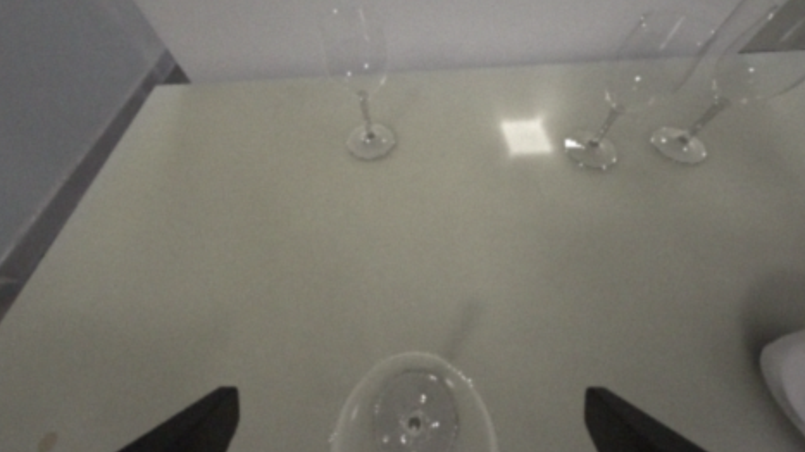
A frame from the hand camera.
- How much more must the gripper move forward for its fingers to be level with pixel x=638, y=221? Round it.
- Close to 21 cm.
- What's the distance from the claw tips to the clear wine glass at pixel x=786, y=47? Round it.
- The clear wine glass at pixel x=786, y=47 is 35 cm away.
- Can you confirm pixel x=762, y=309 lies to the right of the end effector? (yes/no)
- Yes.
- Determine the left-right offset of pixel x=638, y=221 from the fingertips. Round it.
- Around 22 cm right.
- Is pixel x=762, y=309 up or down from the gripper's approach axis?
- In the tool frame, pointing straight at pixel x=762, y=309 requires the gripper to move down.
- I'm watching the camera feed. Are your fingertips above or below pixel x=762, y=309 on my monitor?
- In the picture, the fingertips are below pixel x=762, y=309.
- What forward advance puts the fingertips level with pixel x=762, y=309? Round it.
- 16 cm from the fingertips.
